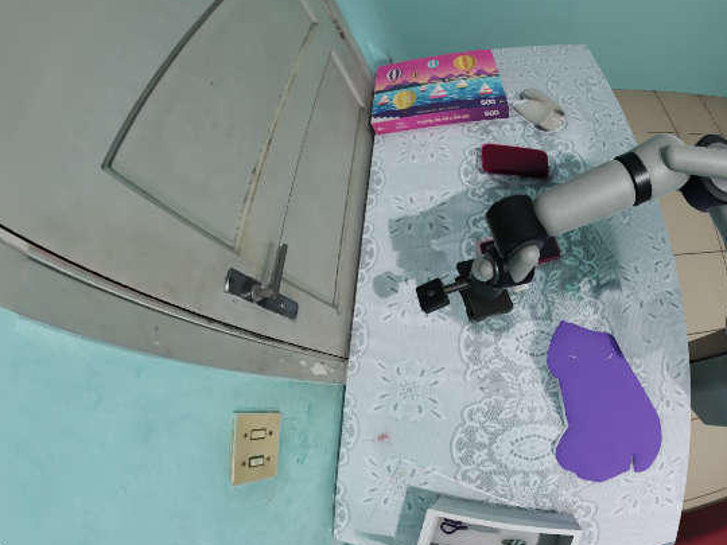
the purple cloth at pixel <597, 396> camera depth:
499 mm
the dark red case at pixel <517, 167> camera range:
701 mm
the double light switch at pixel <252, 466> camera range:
434 mm
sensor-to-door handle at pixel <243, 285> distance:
457 mm
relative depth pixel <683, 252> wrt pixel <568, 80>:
293 mm
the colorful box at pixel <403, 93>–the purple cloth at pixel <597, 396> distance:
944 mm
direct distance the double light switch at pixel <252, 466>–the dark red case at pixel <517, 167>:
809 mm
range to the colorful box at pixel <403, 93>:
904 mm
